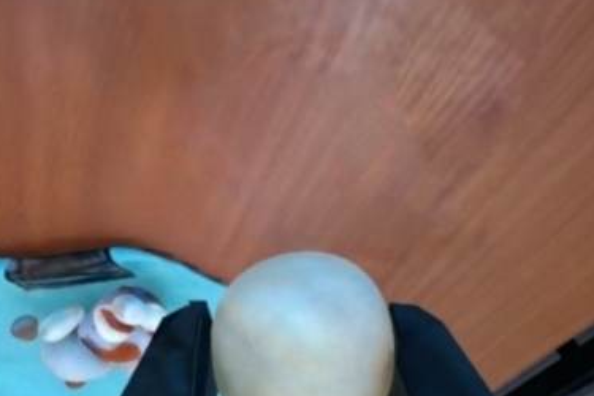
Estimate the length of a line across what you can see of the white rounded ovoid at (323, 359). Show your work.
True size ≈ 3.8 cm
Edge pixels: (212, 359), (394, 359)
Size in the image = 394 - 212 = 182 px
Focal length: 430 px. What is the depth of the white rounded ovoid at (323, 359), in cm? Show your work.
Distance from the camera = focal length * true size / size in the image = 430 * 3.8 / 182 = 9.0 cm
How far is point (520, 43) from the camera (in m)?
0.128
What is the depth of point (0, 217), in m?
0.171
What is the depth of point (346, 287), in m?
0.085
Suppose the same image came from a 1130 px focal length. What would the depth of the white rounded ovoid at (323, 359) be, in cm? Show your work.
Distance from the camera = focal length * true size / size in the image = 1130 * 3.8 / 182 = 23.6 cm
